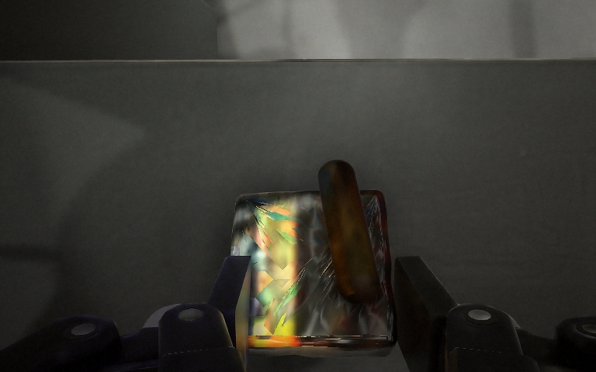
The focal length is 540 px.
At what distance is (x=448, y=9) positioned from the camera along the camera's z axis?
0.982 m

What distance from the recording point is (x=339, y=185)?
146 millimetres

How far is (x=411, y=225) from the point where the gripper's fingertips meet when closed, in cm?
4.9

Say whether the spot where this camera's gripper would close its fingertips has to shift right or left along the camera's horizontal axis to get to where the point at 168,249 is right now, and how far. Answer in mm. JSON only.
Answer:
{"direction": "left", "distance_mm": 51}

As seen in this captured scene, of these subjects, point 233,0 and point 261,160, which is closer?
point 261,160

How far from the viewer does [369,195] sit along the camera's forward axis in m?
0.153

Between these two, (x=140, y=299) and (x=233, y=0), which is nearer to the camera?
(x=140, y=299)

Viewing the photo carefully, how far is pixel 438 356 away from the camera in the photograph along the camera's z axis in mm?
111

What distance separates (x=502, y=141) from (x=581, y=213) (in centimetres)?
3.7

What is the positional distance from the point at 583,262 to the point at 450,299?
0.096 m

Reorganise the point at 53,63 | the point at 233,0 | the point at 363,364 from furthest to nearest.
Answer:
the point at 233,0
the point at 363,364
the point at 53,63

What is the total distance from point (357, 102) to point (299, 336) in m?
0.078

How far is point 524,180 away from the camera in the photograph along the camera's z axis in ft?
0.590

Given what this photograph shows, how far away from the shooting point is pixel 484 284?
0.187m

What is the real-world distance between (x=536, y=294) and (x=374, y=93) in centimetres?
9.0

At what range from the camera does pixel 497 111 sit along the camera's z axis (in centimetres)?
17.5

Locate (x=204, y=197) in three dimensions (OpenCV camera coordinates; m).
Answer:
(-0.031, 0.004, 0.181)

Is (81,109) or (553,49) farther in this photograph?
(553,49)

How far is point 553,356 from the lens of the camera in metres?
0.097

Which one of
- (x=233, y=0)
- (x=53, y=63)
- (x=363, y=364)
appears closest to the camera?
(x=53, y=63)

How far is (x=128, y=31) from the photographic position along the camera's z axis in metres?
0.446

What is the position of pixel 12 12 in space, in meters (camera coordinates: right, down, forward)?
(-0.138, -0.084, 0.263)

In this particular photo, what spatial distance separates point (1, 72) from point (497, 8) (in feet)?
3.183

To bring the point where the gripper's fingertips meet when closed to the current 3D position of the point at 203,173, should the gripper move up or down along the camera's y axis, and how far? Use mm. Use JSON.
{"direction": "up", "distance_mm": 33}

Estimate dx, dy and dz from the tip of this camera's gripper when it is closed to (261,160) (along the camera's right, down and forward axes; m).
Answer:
(-0.019, -0.037, 0.029)

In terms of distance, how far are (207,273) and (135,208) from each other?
3.3cm

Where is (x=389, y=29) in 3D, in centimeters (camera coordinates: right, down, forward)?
(16.6, -28.4, 98.9)
